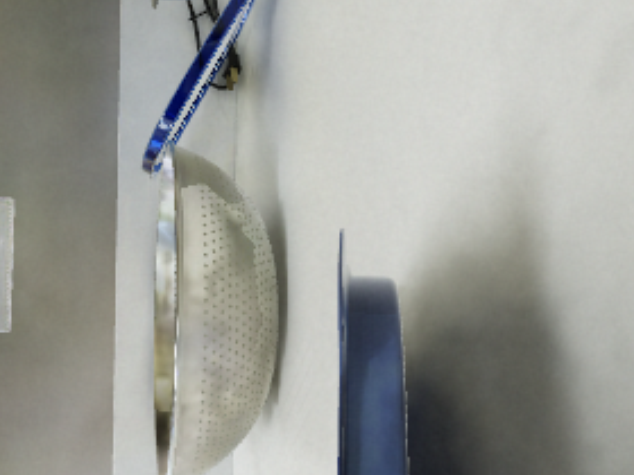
* **more remote of the metal colander at column 191, row 353 and the blue lid at column 232, row 16:** blue lid
* **pixel column 1, row 333 depth from viewpoint (m):** 0.65
* **camera range to pixel column 32, row 324 (m):** 0.66
* **pixel column 62, row 5 camera distance (m):** 0.70
* **closer to camera (pixel column 7, row 351 vs the blue kitchenware at column 361, row 471):** blue kitchenware at column 361, row 471
* **pixel column 123, row 424 distance to camera (m):** 0.65
